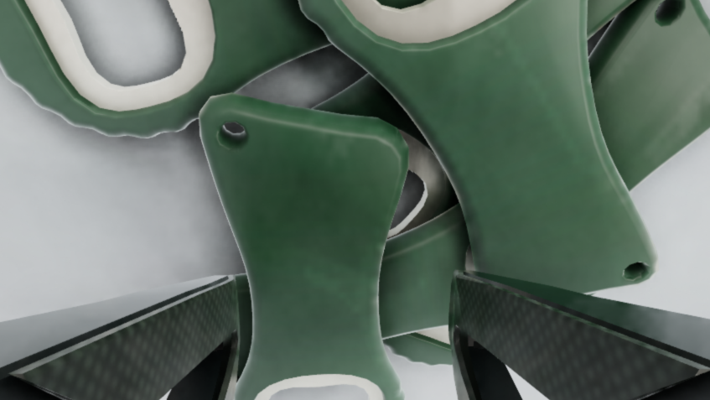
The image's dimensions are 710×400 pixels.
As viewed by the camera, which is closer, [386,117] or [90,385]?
[90,385]

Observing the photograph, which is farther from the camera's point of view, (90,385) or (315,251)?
(315,251)

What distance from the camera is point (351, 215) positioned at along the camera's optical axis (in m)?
0.086

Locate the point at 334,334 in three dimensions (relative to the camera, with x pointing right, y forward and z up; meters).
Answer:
(-0.005, 0.104, -0.030)

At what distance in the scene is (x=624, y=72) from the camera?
0.299 ft

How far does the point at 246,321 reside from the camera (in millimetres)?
108

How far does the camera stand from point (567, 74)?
0.074m

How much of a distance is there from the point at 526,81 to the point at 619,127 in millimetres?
36

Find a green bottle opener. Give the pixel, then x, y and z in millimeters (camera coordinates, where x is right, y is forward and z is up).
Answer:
[286,197], at (-12, 83, 0)

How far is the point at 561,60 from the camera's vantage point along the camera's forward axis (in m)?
0.073

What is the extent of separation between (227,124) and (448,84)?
46 millimetres

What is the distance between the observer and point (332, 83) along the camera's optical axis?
0.093 m

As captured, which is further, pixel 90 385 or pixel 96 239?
pixel 96 239

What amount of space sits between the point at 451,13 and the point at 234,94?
3.6 centimetres

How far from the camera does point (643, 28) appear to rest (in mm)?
87

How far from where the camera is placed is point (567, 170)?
8.5 cm

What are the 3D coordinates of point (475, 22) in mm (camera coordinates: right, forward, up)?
(18, 71, 27)

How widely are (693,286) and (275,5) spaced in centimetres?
14.2
